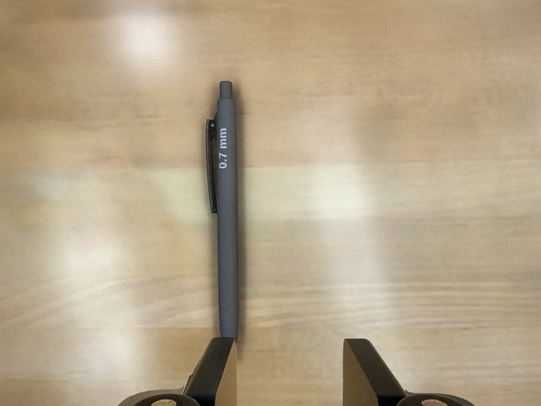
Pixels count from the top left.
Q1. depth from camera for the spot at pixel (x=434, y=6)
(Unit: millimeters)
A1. 223 mm.

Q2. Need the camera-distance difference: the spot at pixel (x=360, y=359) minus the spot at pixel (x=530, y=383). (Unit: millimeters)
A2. -116 mm.

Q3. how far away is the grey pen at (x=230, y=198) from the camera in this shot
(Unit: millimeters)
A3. 220 mm.

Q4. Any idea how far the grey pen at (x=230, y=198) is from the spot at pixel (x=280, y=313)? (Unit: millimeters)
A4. 61 mm.

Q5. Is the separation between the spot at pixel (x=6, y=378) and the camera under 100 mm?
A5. No.

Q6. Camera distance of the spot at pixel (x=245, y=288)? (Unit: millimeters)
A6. 229 mm.

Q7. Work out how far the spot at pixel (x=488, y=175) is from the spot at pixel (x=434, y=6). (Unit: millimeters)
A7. 85 mm.

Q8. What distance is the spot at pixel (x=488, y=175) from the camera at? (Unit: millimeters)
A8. 219 mm.

